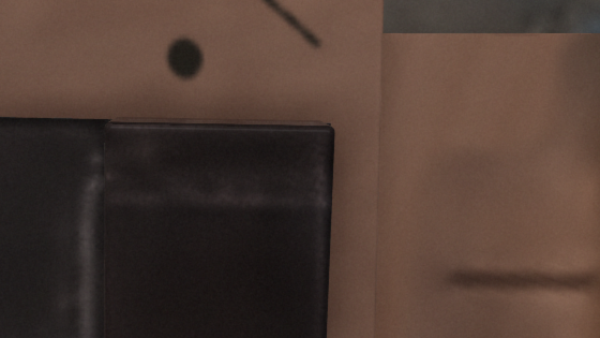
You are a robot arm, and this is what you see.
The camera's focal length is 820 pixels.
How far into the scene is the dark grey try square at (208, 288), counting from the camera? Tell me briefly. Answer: Close to 122 millimetres.
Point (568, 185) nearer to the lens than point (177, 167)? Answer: No
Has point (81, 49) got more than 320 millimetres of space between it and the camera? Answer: No
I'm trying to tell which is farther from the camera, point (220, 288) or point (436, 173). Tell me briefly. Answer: The farther one is point (436, 173).
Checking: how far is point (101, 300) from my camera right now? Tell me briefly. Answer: Looks like 126 millimetres.
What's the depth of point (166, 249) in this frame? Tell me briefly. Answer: I'd say 121 millimetres.
